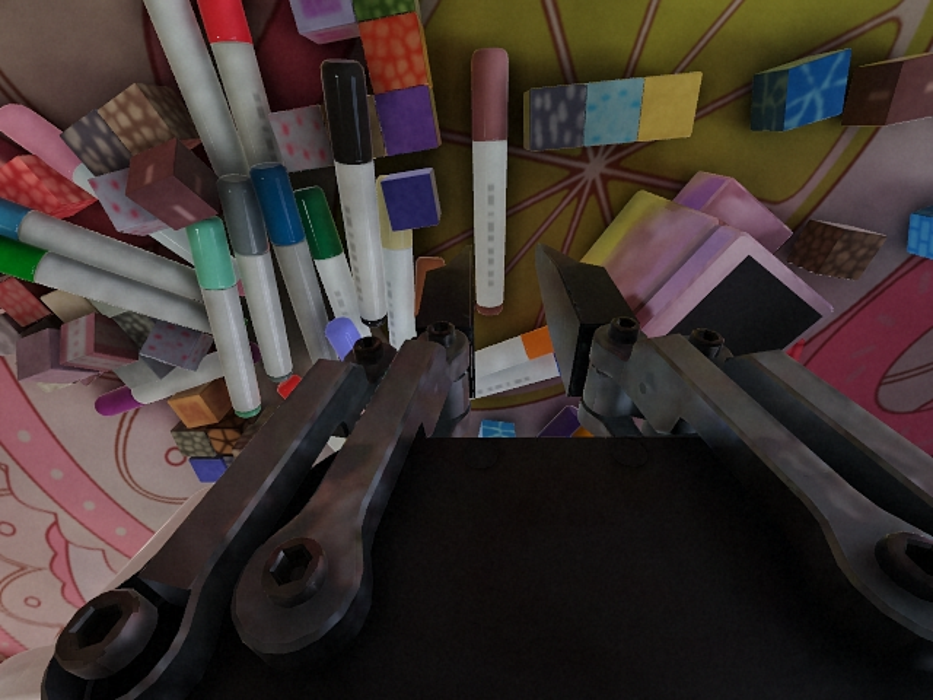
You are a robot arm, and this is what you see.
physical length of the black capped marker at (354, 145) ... 10 cm
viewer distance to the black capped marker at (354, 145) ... 13 cm
